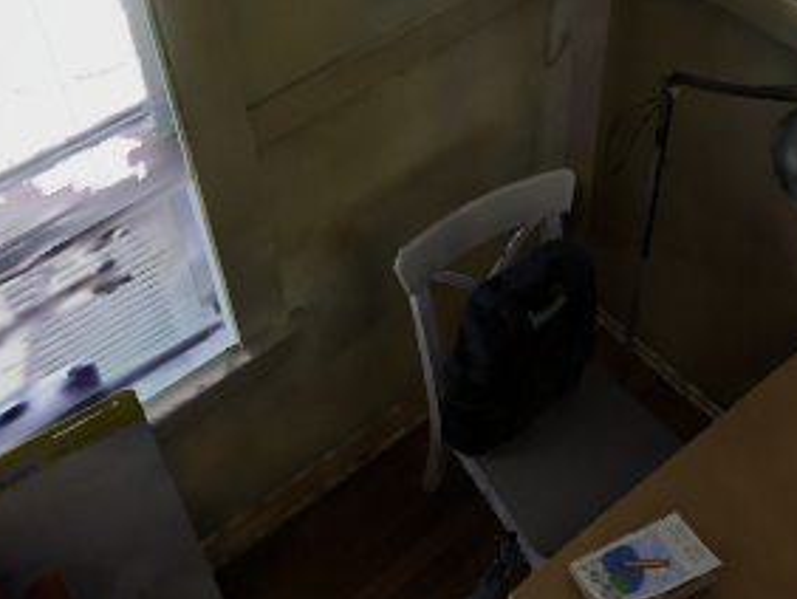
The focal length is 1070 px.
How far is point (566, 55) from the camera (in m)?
2.302
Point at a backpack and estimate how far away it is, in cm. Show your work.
Position in the image: (524, 340)
Endpoints: (443, 405), (598, 277)
Apparent size = sqrt((598 - 443)^2 + (405 - 277)^2) = 201 px
Actual size ≈ 39.8 cm
Depth = focal length * actual size / apparent size = 1070 * 39.8 / 201 = 211.9 cm
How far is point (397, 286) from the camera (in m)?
2.396
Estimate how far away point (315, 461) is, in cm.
260.7
